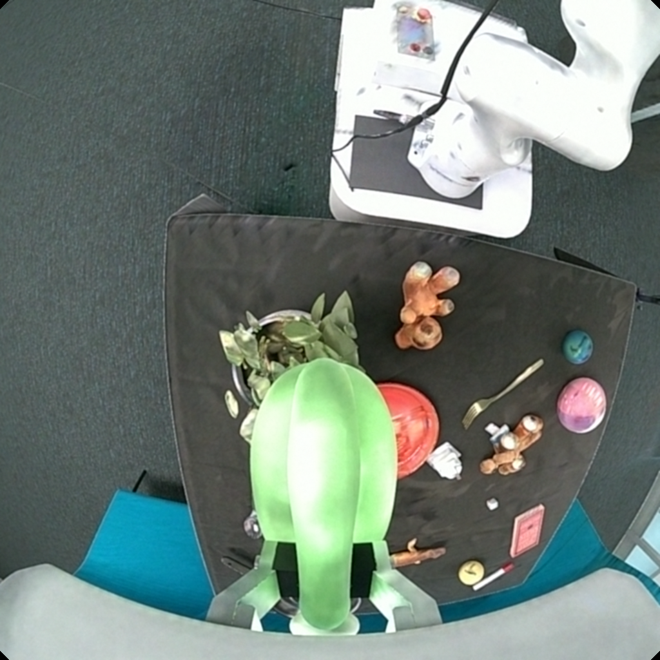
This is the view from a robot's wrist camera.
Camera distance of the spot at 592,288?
It's about 19.4 inches away.
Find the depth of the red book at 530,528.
Estimated at 23.3 inches.
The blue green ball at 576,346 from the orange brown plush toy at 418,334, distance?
Close to 12.8 inches.
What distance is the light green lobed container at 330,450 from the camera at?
That's 3.0 inches.
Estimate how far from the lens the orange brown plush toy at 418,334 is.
It's roughly 17.7 inches from the lens.
